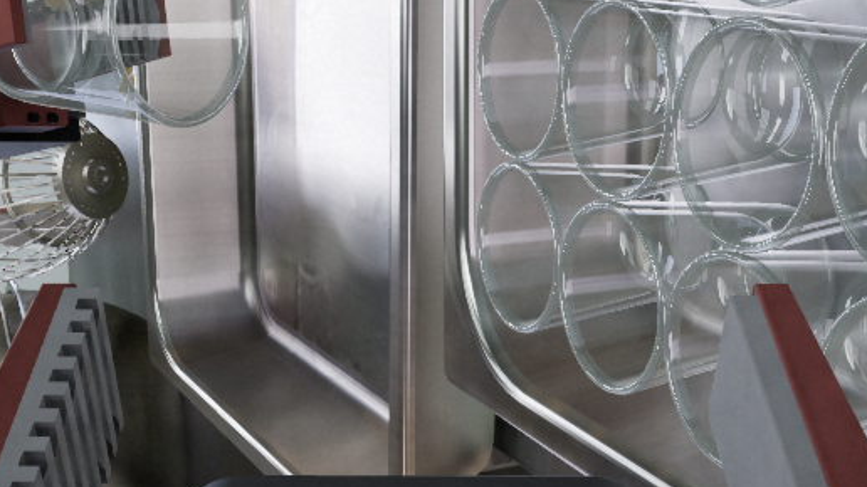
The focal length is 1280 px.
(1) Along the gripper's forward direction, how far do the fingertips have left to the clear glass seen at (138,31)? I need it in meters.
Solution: Looks like 0.222 m.
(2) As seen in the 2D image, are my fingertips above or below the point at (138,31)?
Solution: The fingertips appear below the point at (138,31) in the 2D image.
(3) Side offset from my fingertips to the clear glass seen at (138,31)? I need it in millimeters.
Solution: My estimate is 79 mm to the left.
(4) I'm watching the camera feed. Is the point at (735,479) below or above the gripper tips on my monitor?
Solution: In the photo, the point at (735,479) is below the gripper tips.
